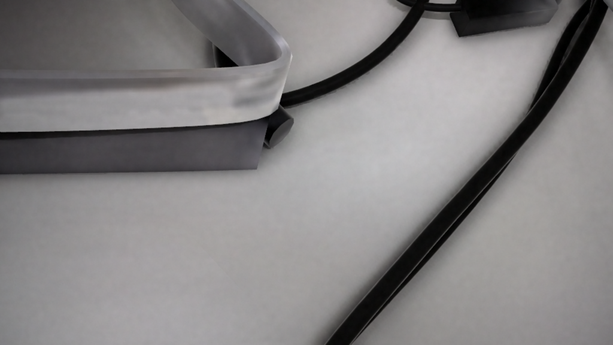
Operator: Camera distance of the spot at pixel <492, 142>? A rough figure will do.
Robot: Around 12 inches
Operator: Please verify whether the lens is less than 20 inches from the spot at pixel <27, 284>. (Y/N)
Robot: Y
Operator: The spot at pixel <269, 241> and the spot at pixel <478, 253>: distance? A rough figure will do.
Robot: Around 3 inches
Operator: camera to the spot at pixel <478, 253> distance pls
A rough figure will do.
Robot: Around 11 inches
